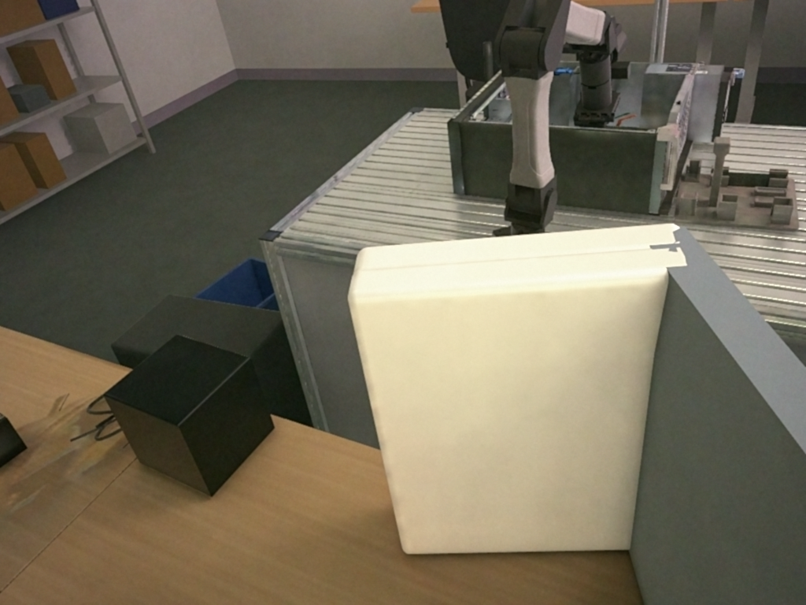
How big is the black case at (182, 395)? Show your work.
Real size ≈ 22.0 cm
Endpoints: (149, 355), (240, 466)
Size in the image = sqrt((240 - 149)^2 + (466 - 355)^2) = 144 px
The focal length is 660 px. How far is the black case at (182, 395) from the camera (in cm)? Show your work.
Distance from the camera = focal length * real size / size in the image = 660 * 22.0 / 144 = 100.8 cm
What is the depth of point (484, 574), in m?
0.82
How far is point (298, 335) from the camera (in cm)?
161.0
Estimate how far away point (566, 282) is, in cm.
59.3
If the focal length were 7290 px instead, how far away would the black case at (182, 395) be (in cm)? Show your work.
Distance from the camera = focal length * real size / size in the image = 7290 * 22.0 / 144 = 1113.8 cm
